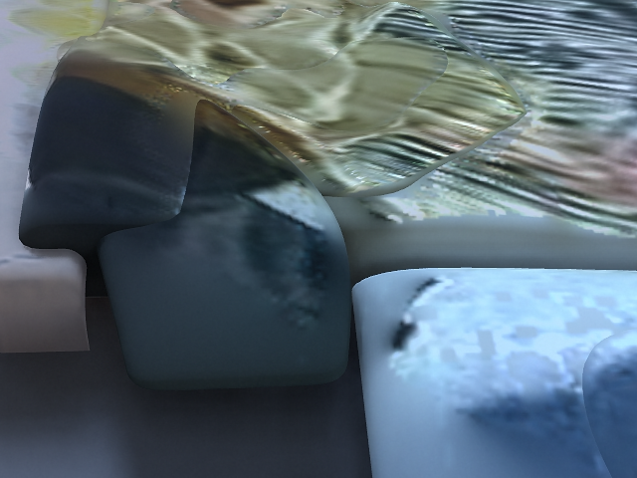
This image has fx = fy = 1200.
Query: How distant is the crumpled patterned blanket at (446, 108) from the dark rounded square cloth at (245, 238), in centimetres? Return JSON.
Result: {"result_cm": 17.1}
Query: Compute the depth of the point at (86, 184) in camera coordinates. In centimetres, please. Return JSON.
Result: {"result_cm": 68.5}
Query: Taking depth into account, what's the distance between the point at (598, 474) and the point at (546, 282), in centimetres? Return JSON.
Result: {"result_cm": 12.9}
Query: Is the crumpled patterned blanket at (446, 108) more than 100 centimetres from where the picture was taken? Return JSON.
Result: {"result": false}
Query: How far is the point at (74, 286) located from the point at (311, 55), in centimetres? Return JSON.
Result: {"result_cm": 24.2}
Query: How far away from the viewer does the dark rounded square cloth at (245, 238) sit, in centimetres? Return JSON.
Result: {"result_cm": 66.7}
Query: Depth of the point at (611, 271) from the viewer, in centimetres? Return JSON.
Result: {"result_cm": 68.0}
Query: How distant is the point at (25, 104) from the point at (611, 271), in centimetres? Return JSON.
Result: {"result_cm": 37.4}
